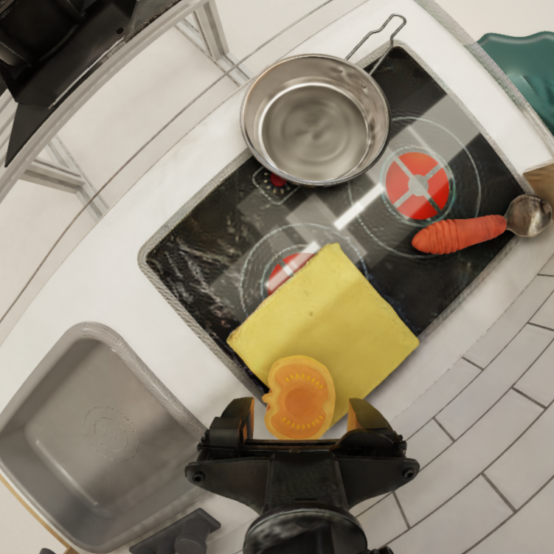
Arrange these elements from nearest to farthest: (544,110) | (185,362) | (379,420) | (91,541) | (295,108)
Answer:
(379,420) < (295,108) < (185,362) < (91,541) < (544,110)

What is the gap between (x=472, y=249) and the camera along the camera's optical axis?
9.60 inches

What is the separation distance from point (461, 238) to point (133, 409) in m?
0.328

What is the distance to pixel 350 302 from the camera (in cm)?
24.2

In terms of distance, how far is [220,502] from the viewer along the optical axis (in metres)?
0.269

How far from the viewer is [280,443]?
158mm

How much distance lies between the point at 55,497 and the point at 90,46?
17.19 inches

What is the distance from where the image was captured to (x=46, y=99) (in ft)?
0.630

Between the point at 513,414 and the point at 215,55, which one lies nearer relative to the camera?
the point at 513,414

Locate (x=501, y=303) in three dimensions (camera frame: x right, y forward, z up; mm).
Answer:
(181, 250, -23)

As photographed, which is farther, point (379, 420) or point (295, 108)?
point (295, 108)

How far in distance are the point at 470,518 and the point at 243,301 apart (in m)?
0.197

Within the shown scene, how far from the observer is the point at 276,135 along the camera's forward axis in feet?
0.785

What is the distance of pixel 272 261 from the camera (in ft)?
0.817

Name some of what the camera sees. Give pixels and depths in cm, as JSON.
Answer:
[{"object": "silver metal pot", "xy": [282, 125], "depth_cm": 23.9}, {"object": "red handled spoon", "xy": [463, 233], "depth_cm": 22.7}, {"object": "halved orange fruit", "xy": [304, 388], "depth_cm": 21.6}]

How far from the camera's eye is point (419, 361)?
0.255 metres

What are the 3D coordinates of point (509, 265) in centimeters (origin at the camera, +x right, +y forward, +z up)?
(18.8, 24.8, 0.8)

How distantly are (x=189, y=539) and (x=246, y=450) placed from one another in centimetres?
16.7
